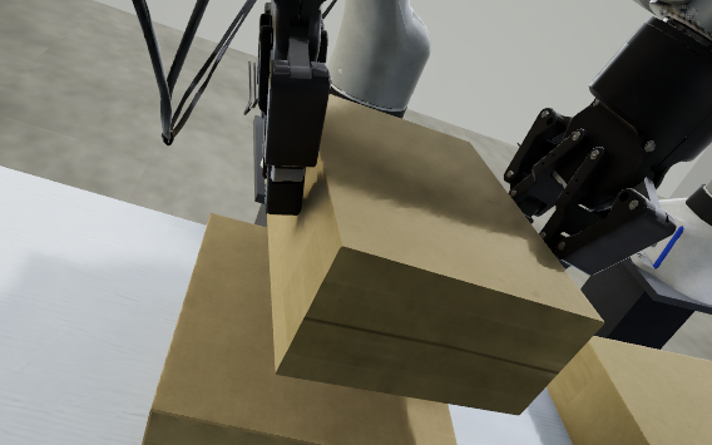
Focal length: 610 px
(1) Of the brown carton at (481, 321) and the point at (261, 374), which has the smaller depth?
Solution: The brown carton at (481, 321).
(2) From the camera, how far is the point at (591, 123)?
Solution: Approximately 0.399 metres.
(3) Report the depth value at the point at (281, 344).
Solution: Approximately 0.313 metres.
(4) Is it the point at (16, 297) or the point at (315, 45) that's farther from the camera?
Solution: The point at (16, 297).
(5) In three-dimensional space, how far apart are the point at (591, 123) and the brown carton at (481, 321)?
Solution: Approximately 0.168 metres.
(6) Is the point at (522, 361) more than 0.2 metres from where the picture was taken?
Solution: Yes.
(7) how far is the point at (261, 374) from the point at (281, 344) in real life
Solution: Approximately 0.080 metres.
(8) Any idea how far the point at (522, 361) is from the point at (702, 118)?
Solution: Approximately 0.163 metres.
